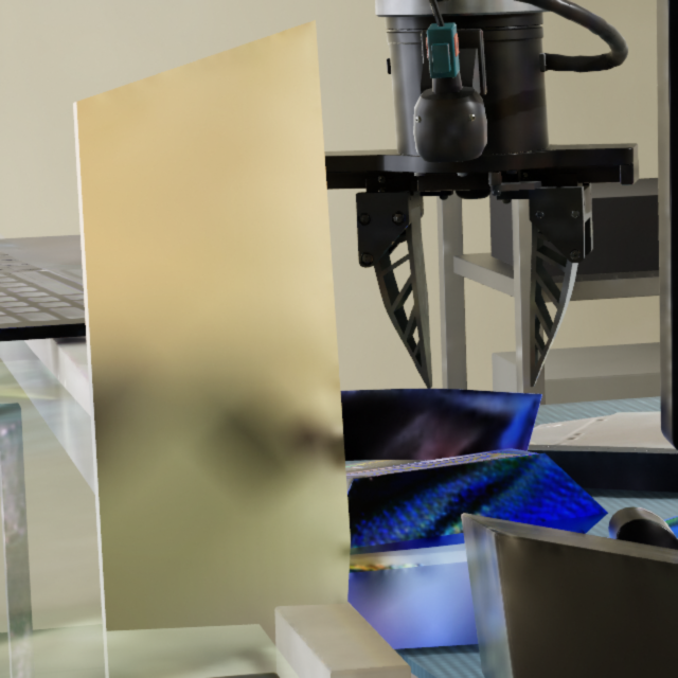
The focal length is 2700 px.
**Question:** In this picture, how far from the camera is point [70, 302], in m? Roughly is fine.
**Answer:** Approximately 1.27 meters.

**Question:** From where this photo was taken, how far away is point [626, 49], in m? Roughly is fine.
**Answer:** Approximately 1.13 meters.

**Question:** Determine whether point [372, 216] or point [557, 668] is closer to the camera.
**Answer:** Point [557, 668].

